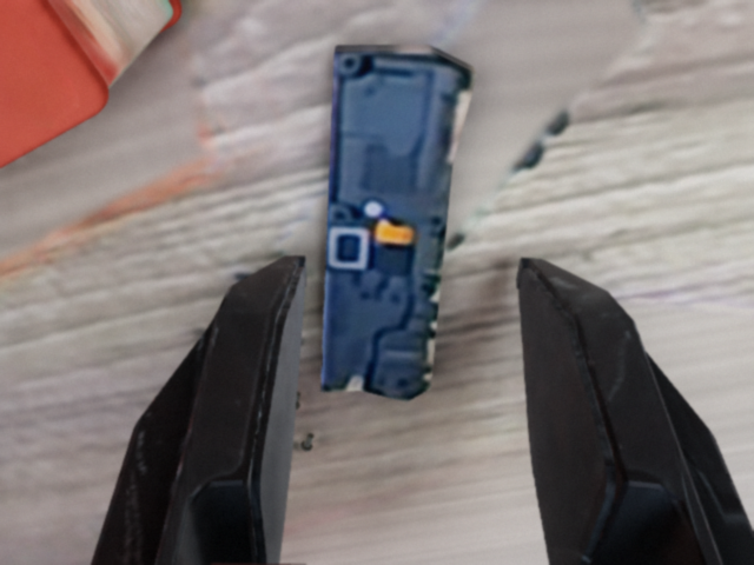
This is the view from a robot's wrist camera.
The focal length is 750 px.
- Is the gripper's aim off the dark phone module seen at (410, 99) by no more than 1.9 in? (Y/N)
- Y
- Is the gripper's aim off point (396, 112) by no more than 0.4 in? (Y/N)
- N
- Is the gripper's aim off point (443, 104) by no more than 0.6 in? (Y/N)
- N
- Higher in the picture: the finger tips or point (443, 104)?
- point (443, 104)
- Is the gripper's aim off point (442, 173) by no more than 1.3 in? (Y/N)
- Y
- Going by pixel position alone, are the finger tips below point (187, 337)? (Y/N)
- N
